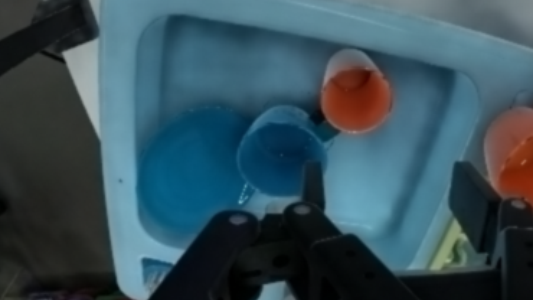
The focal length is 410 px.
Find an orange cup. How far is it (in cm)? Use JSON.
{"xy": [362, 107], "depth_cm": 26.0}
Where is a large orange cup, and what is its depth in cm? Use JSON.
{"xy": [530, 144], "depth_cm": 23.0}
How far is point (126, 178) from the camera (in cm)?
24.9
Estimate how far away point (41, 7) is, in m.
0.286
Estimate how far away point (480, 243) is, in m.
0.132
